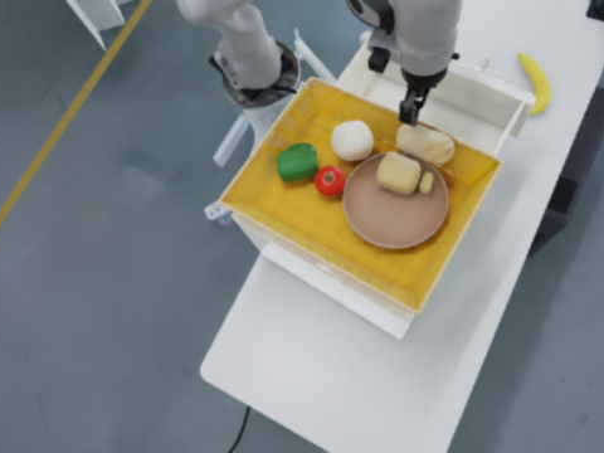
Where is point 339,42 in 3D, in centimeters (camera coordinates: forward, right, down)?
(241.4, 17.5, -87.7)

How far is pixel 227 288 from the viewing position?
2.110m

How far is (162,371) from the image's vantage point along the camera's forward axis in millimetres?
2037

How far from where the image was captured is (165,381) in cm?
202.3

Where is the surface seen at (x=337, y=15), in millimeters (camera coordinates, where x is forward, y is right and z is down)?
(2463, 173, -1023)

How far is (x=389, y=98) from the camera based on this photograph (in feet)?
4.104

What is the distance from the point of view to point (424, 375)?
120.0cm

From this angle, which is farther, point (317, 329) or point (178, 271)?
point (178, 271)

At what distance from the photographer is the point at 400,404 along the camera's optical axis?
1187mm

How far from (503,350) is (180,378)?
4.097ft

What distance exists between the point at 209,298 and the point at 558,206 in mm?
1337

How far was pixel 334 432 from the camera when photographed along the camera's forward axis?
118.7 cm

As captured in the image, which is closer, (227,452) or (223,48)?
(223,48)

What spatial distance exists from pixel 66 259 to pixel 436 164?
6.026 ft

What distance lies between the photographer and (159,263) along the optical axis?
2.186 metres

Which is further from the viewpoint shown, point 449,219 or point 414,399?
point 414,399

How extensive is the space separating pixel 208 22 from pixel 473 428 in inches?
62.88

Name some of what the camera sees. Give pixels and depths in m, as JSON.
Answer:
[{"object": "pale bread loaf", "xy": [432, 145], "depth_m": 0.960}, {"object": "red tomato", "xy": [326, 183], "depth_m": 0.979}, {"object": "yellow banana", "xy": [525, 59], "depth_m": 1.386}, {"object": "green vegetable", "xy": [293, 164], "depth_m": 0.988}]
